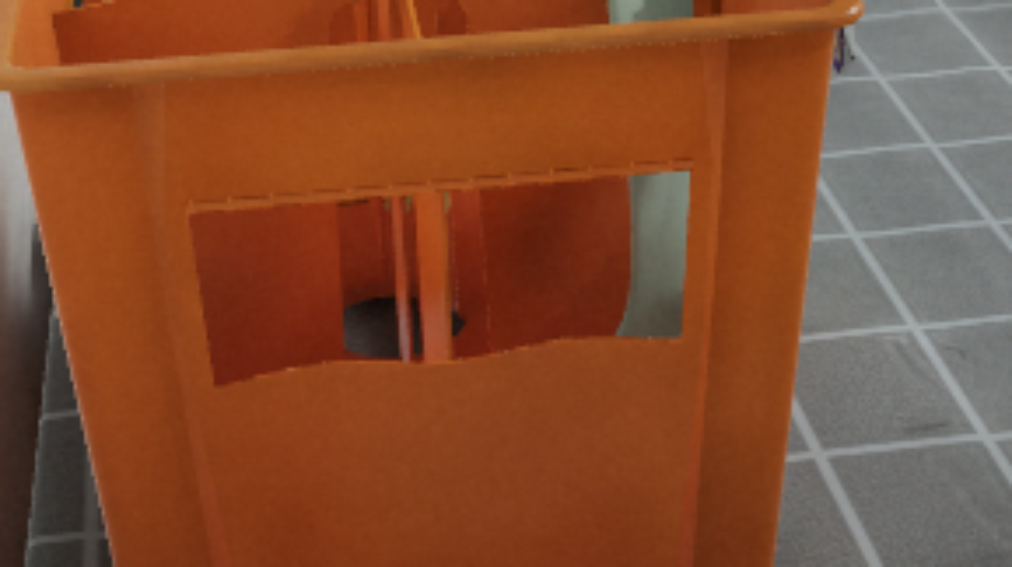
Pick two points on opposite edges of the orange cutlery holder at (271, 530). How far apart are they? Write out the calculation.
Physical size ≈ 12.4 cm
Edge pixels: (49, 271), (808, 271)
Size in the image = 808 - 49 = 759 px
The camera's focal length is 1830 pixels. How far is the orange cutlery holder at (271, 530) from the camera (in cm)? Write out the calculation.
Depth = focal length · physical size / size in the image = 1830 · 12.4 / 759 = 29.9 cm
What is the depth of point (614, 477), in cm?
32.4
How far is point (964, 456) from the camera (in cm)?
40.5
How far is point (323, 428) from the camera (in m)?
0.308
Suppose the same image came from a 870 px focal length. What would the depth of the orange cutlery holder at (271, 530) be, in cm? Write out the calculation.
Depth = focal length · physical size / size in the image = 870 · 12.4 / 759 = 14.2 cm
